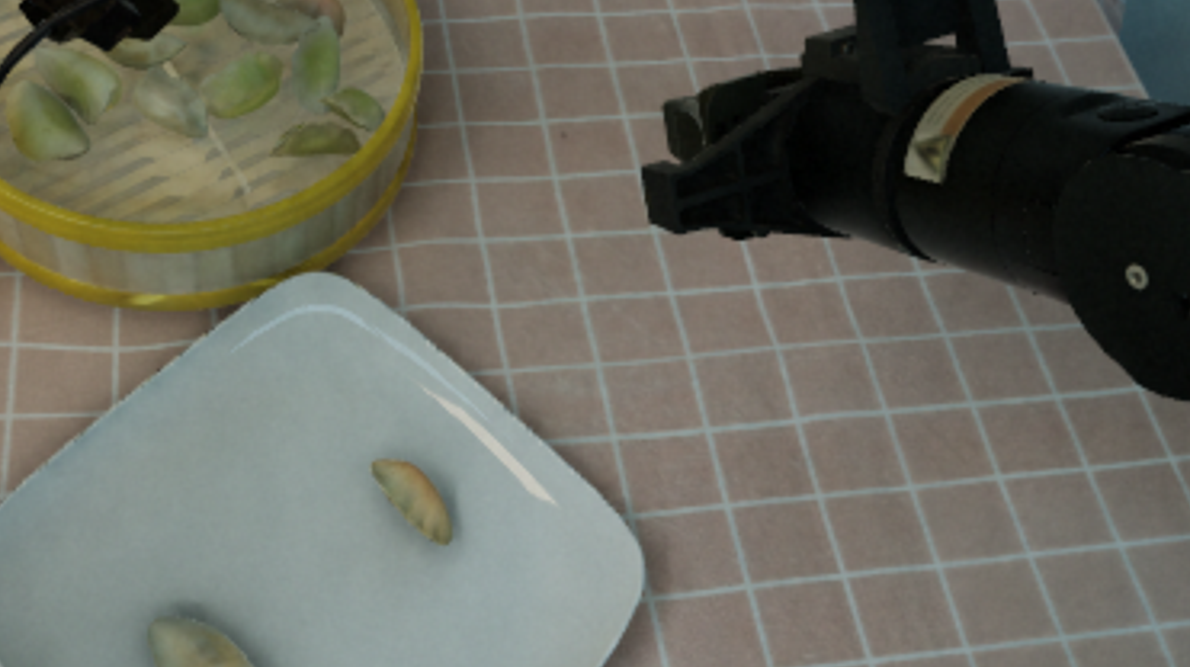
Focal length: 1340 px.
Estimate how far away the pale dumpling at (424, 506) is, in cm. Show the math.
True size: about 4.7 cm
Edges: (377, 458), (451, 533)
Size in pixels = sqrt((451 - 377)^2 + (533 - 458)^2) = 105 px
Depth = focal length * true size / size in pixels = 1340 * 4.7 / 105 = 60.0 cm
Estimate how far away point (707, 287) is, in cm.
70.9
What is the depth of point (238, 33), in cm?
71.5
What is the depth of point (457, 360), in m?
0.667
